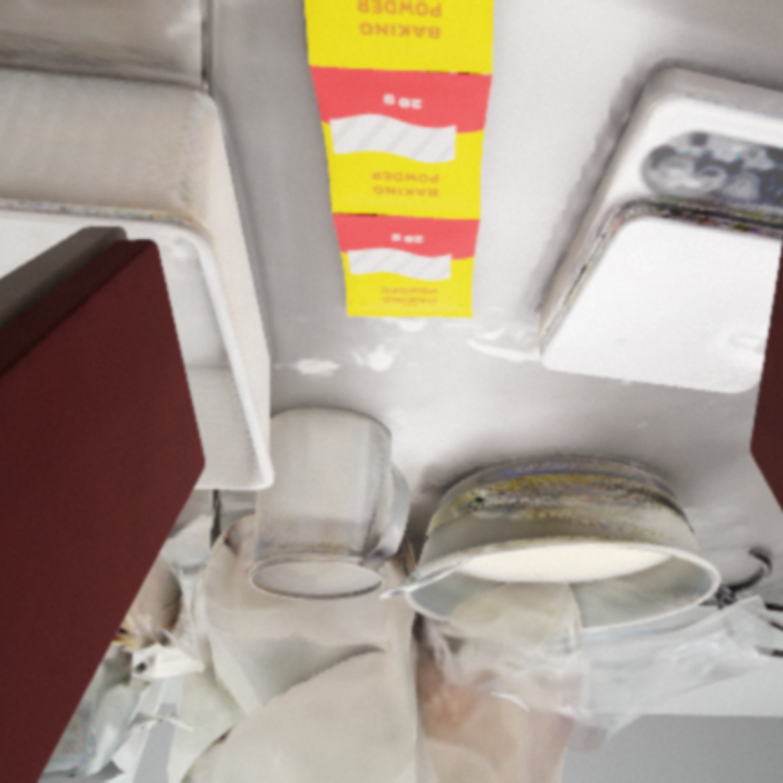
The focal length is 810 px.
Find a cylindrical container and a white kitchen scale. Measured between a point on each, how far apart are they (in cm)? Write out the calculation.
Cylindrical container: pixel (321, 448), depth ~ 50.5 cm
White kitchen scale: pixel (704, 160), depth ~ 31.0 cm
Offset in the image plane ~ 22.8 cm
Depth offset = 50.5 - 31.0 = 19.5 cm
Distance = sqrt(offset in the image plane**2 + depth offset**2) = sqrt(22.8**2 + 19.5**2) = 30.0 cm
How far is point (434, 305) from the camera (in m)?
0.418
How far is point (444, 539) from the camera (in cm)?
58.2
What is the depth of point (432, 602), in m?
0.676
